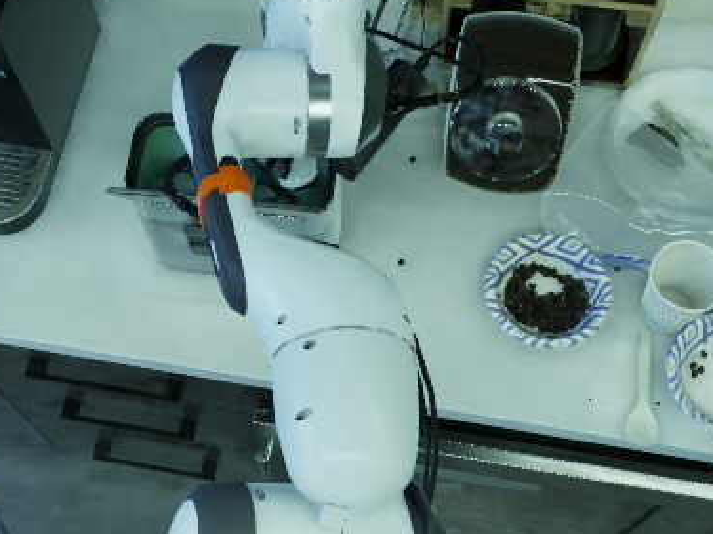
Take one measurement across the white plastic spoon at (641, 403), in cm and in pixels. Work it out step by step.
Actual size ≈ 14.4 cm
Endpoints: (641, 329), (641, 446)
Size in the image = 446 - 329 = 117 px
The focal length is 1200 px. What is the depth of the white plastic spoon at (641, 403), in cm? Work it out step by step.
Depth = focal length * actual size / size in the image = 1200 * 14.4 / 117 = 147.7 cm
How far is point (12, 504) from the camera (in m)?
2.337
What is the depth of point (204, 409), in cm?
174.1
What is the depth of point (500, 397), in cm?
145.4
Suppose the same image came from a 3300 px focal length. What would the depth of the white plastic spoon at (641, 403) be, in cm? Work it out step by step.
Depth = focal length * actual size / size in the image = 3300 * 14.4 / 117 = 406.2 cm
